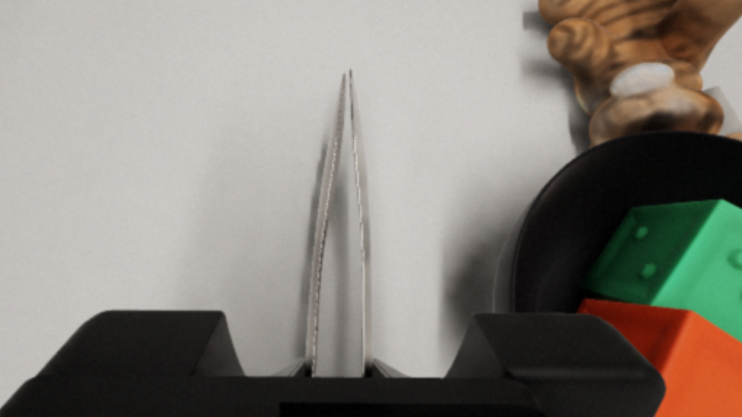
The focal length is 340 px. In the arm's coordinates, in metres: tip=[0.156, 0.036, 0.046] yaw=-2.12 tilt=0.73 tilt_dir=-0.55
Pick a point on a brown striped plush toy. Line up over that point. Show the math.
Brown striped plush toy: pixel (652, 35)
Spot straight below the gripper: (335, 354)
Gap right in the image ≈ 0.189 m
Gap up in the image ≈ 0.176 m
Image right, in the arm's axes = (cos(yaw), sin(yaw)) = (cos(-2.12), sin(-2.12)) = (-0.522, -0.853)
Image up, in the arm's axes = (-sin(yaw), cos(yaw)) = (0.853, -0.522)
Move = gap right * image right + gap up * image up = 0.189 * (-0.522, -0.853) + 0.176 * (0.853, -0.522) = (0.051, -0.253) m
Target = tip + move = (0.156, 0.036) + (0.051, -0.253) = (0.207, -0.217) m
Distance to move = sqrt(0.051^2 + (-0.253)^2) = 0.258 m
Already lined up (within 0.02 m)? 0.258 >= 0.02, so no
